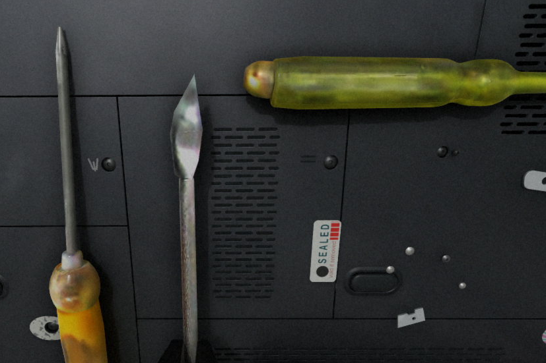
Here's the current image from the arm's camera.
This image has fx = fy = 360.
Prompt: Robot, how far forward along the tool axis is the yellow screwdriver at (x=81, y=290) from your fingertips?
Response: 0.005 m

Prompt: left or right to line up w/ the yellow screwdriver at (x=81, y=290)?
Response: left

